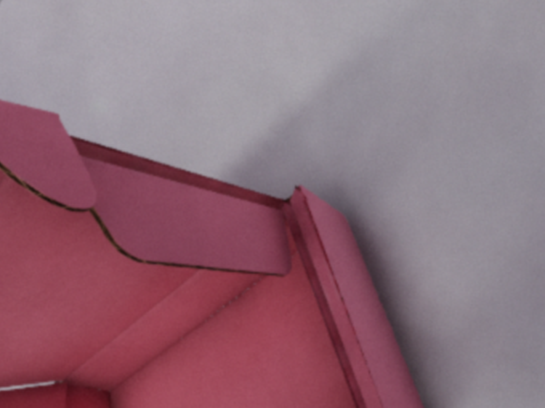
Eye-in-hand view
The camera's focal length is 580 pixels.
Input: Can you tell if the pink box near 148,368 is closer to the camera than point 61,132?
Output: no
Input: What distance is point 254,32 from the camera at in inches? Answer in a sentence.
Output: Measured from the camera, point 254,32 is 10.4 inches away.
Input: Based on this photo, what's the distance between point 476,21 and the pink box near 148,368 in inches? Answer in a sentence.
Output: The direct distance between point 476,21 and the pink box near 148,368 works out to 6.6 inches.
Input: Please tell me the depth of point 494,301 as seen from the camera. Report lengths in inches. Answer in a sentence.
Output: From the viewpoint of this photo, point 494,301 is 5.7 inches away.
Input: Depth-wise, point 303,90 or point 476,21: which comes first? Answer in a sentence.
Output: Between point 303,90 and point 476,21, the one more in the foreground is point 476,21.
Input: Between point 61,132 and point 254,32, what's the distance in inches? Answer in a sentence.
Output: Taking depth into account, point 61,132 and point 254,32 are 6.8 inches apart.
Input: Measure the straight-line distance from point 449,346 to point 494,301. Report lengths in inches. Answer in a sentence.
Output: Measured in 3D, the distance from point 449,346 to point 494,301 is 0.7 inches.
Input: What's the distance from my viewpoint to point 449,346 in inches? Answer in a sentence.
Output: Seen from the camera, point 449,346 lies at a depth of 5.9 inches.
